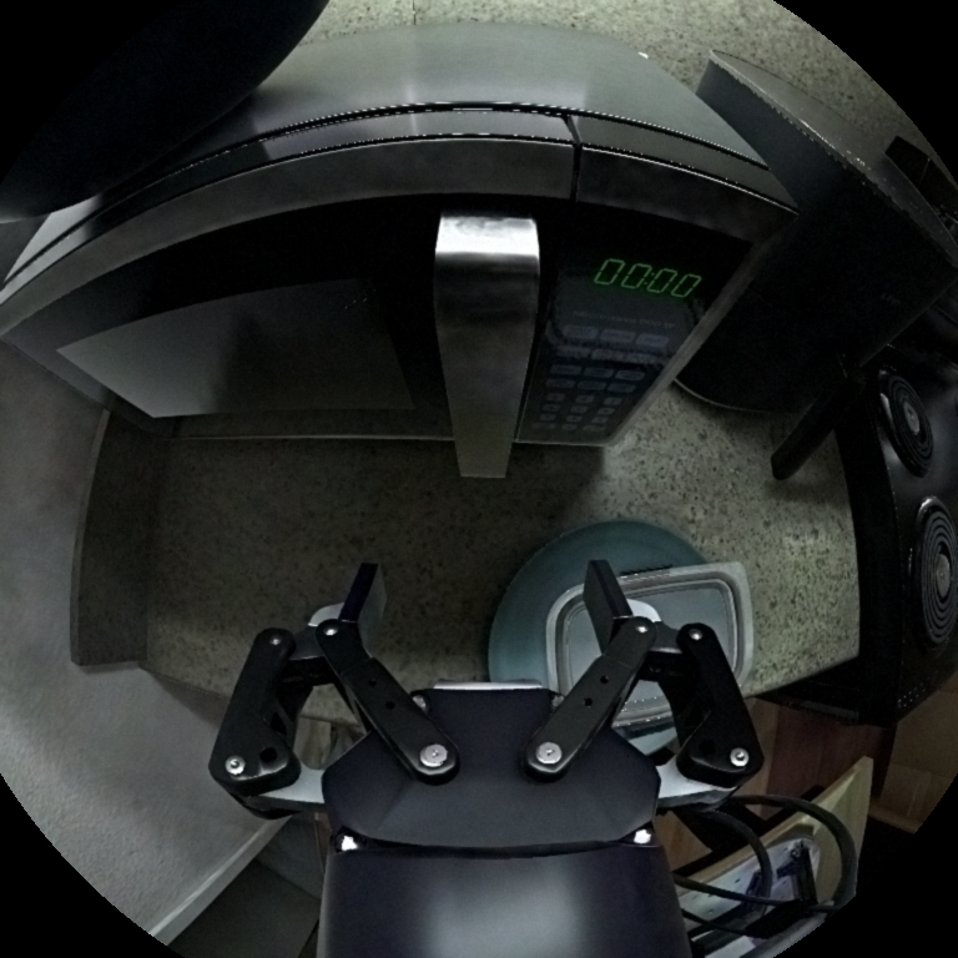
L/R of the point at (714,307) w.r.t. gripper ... Right.
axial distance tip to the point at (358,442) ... 19.9 cm.
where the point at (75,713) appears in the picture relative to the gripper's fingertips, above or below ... Below.
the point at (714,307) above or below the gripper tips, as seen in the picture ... Above.
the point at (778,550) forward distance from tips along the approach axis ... 12.7 cm.
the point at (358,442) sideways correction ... Left by 11.7 cm.
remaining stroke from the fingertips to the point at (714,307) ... 1.3 cm.
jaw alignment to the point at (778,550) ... Right by 32.0 cm and down by 9.6 cm.
